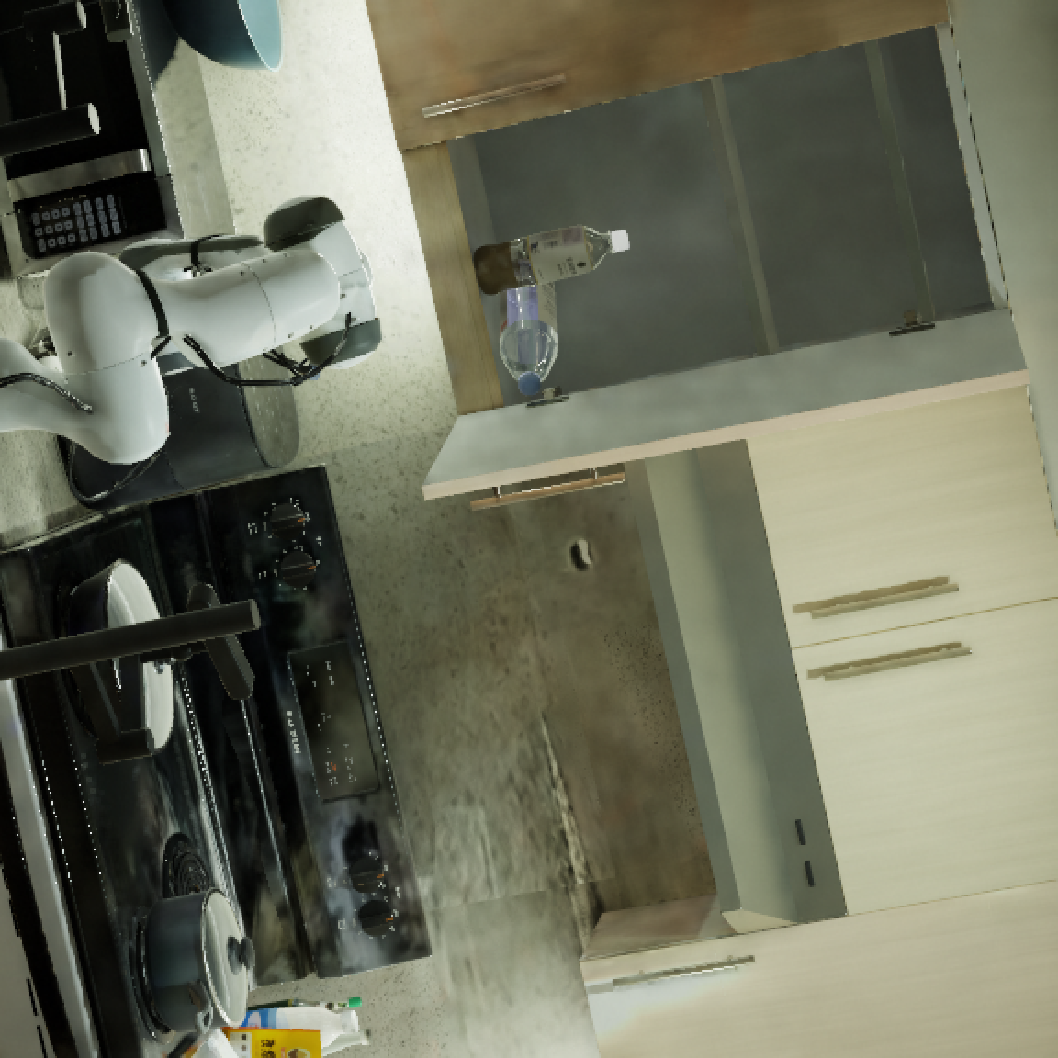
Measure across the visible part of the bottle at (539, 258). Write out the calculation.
True size ≈ 19.4 cm
Endpoints: (475, 273), (611, 242)
Apparent size = √((611 − 475)² + (273 − 242)²) = 139 px
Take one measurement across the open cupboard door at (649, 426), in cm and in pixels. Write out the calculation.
True size ≈ 76.9 cm
Endpoints: (430, 470), (1023, 353)
Apparent size = √((1023 − 430)² + (470 − 353)²) = 604 px
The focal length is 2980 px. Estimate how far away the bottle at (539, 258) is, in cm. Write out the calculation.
Distance from the camera = focal length × true size / apparent size = 2980 × 19.4 / 139 = 415.9 cm
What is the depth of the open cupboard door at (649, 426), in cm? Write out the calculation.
Distance from the camera = focal length × true size / apparent size = 2980 × 76.9 / 604 = 379.4 cm
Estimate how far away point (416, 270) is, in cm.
447.2
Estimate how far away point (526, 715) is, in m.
4.515
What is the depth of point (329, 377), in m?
4.515
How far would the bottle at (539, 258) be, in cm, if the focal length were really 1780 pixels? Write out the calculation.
Distance from the camera = focal length × true size / apparent size = 1780 × 19.4 / 139 = 248.4 cm
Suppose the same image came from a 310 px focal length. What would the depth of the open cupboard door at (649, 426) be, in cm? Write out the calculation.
Distance from the camera = focal length × true size / apparent size = 310 × 76.9 / 604 = 39.5 cm
